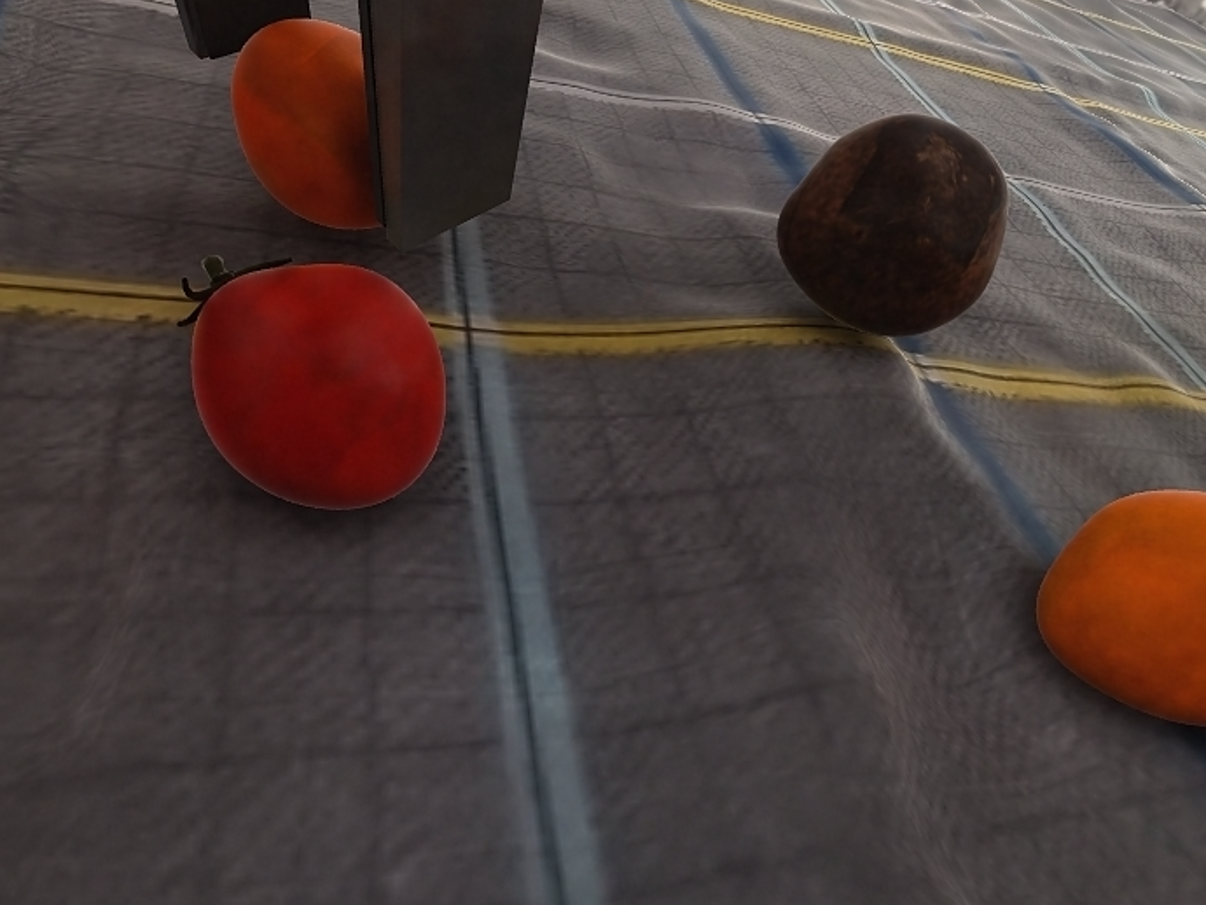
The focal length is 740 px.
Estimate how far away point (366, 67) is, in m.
0.100
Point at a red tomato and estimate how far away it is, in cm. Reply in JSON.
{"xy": [327, 418], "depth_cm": 8.4}
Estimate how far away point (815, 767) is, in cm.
9.1
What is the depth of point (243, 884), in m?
0.072
